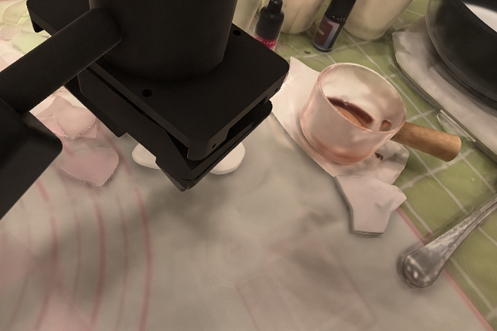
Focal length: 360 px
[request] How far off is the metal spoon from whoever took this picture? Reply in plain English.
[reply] I'd say 23.5 centimeters.
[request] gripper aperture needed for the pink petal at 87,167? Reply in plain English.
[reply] I'd estimate 3.4 centimeters.
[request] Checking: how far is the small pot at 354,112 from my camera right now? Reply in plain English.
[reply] The small pot at 354,112 sits about 29.0 centimeters away.
